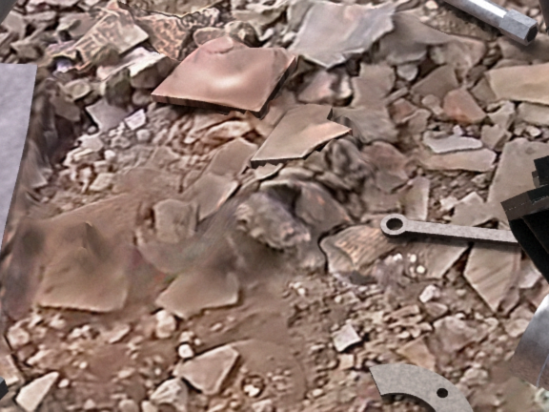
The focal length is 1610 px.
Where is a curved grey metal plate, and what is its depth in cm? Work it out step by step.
Location: (390, 376)
Endpoints: (369, 372), (467, 400)
Size in pixels = sqrt((467 - 369)^2 + (400 - 372)^2) = 102 px
Actual size: about 6.1 cm
Depth = focal length * actual size / size in pixels = 1610 * 6.1 / 102 = 96.3 cm
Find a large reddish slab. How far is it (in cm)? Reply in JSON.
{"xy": [225, 81], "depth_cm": 113.2}
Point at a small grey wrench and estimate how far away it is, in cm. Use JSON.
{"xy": [457, 235], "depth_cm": 103.0}
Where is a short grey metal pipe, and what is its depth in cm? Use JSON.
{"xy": [496, 14], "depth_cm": 115.2}
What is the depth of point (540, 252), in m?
0.84
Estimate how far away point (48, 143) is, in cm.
113.4
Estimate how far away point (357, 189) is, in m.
1.06
